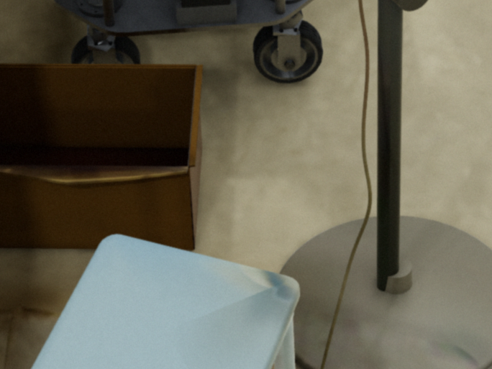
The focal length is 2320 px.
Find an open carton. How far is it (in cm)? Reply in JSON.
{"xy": [57, 175], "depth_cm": 413.1}
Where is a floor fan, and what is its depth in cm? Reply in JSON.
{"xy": [389, 341], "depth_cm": 407.8}
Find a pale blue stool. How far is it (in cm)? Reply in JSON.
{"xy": [123, 333], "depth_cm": 334.4}
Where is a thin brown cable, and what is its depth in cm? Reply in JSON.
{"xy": [368, 208], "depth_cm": 379.1}
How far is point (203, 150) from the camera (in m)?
4.493
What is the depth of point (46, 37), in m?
4.750
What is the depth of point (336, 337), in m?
4.096
